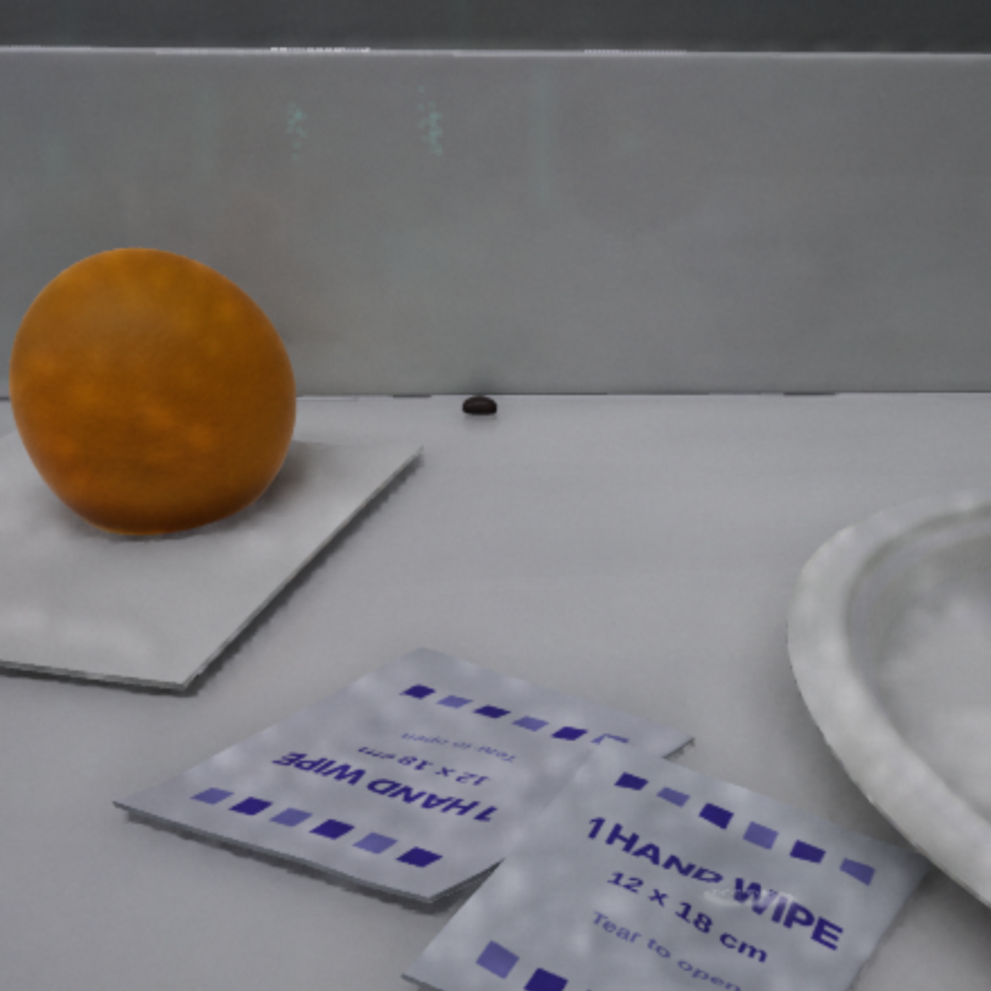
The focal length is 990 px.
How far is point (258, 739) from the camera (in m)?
0.164
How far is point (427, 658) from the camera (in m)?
0.185
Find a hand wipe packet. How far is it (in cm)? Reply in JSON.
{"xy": [393, 793], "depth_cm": 15.2}
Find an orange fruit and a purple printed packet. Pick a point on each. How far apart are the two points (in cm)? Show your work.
Orange fruit: at (206, 373), depth ≈ 21.8 cm
Purple printed packet: at (773, 899), depth ≈ 13.2 cm
Gap in the image plane ≈ 13.8 cm
Depth gap = 21.8 - 13.2 = 8.6 cm
Total distance = √(gap in the image plane² + depth gap²) = √(13.8² + 8.6²) = 16.3 cm
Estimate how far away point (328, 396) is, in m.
0.322
